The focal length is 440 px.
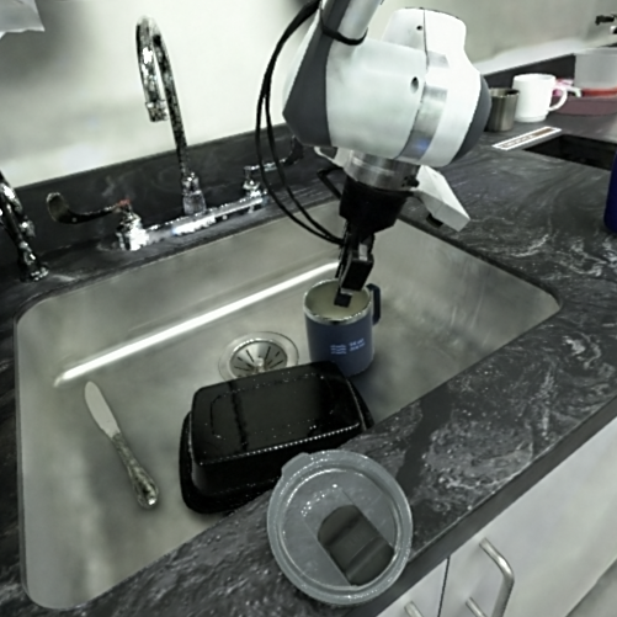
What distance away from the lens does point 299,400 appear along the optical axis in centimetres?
51.2

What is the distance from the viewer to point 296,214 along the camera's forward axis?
710mm

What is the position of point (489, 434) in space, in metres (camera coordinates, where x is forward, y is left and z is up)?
(0.357, -0.136, -0.090)

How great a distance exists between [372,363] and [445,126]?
35.4 cm

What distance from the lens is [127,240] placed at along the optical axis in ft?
2.01

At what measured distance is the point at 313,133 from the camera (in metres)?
0.36

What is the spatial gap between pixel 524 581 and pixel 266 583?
41.3 centimetres

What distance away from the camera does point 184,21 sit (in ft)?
1.90

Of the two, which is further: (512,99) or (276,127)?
(512,99)

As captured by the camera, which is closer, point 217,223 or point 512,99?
point 217,223

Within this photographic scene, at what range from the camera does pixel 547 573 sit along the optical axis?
62.6cm

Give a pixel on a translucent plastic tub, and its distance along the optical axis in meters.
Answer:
(613,65), 0.918 meters

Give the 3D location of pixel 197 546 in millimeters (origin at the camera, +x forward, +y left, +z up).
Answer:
(305, 73, -149)

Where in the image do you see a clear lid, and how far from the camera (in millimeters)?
[312,519], 305 millimeters

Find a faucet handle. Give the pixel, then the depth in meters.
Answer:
(63, 212), 0.546 meters

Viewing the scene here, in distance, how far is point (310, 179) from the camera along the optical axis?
79.2 cm

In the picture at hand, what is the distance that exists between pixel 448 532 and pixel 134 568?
0.977 ft

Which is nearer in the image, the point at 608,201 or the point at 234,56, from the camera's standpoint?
the point at 608,201

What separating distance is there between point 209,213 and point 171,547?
1.408 feet

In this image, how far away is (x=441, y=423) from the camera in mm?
367
